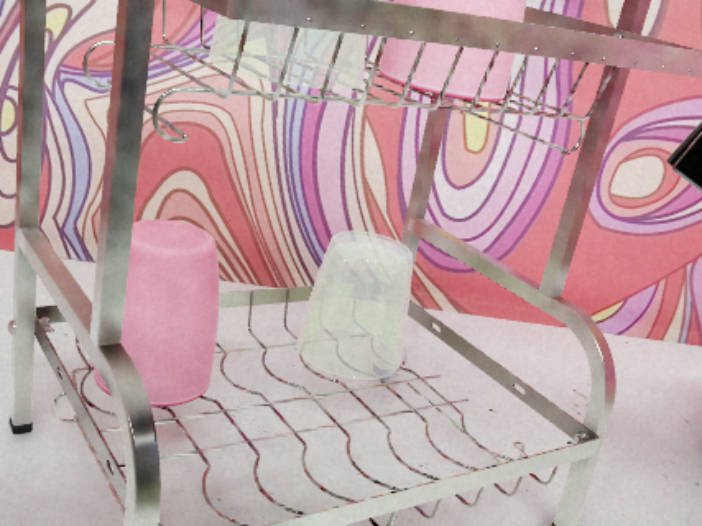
Along the camera's viewing axis, the clear green cup at [357, 275] is 586 mm out.
Out of the silver dish rack at [449, 27] and the spot at pixel [431, 454], the one further from the camera is the spot at pixel [431, 454].
The z-distance from the camera to the spot at pixel [28, 43] is 466 mm.
The spot at pixel [556, 382] appears at a camera distance of 792 mm.
Between the spot at pixel [300, 365] and the spot at pixel [607, 96], the one that lies farther from the camera is the spot at pixel [300, 365].
